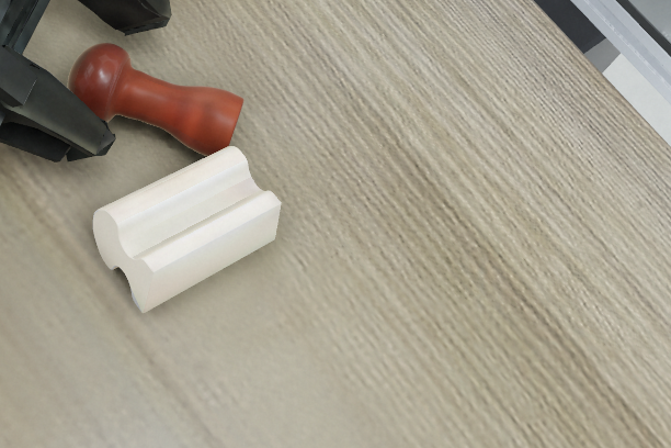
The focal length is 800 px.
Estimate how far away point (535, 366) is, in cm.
29.2
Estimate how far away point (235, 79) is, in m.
0.309
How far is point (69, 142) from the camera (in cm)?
24.1
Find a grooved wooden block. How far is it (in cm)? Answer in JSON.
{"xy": [214, 208], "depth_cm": 25.7}
